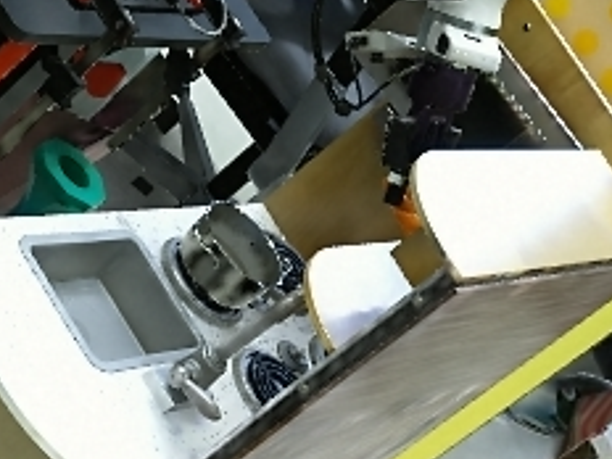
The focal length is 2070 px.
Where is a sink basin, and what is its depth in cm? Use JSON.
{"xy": [120, 296], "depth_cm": 252.4}
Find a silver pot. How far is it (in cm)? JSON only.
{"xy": [241, 257], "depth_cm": 260.0}
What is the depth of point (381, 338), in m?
2.094
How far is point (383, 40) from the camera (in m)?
2.410
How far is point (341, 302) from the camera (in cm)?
222.3
